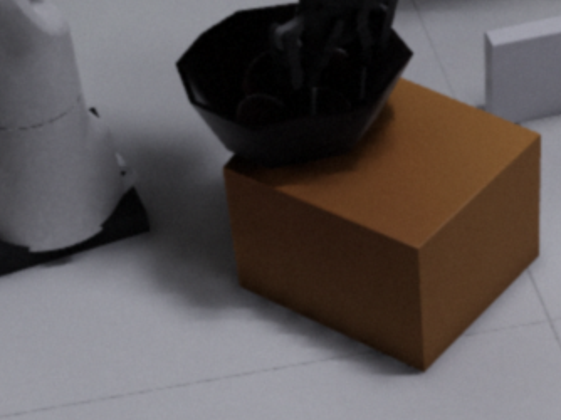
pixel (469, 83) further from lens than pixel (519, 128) yes
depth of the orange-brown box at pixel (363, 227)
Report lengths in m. 1.40 m
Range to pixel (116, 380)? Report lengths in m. 1.49 m
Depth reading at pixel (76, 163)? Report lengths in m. 1.58 m
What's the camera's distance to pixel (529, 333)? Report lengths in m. 1.49 m
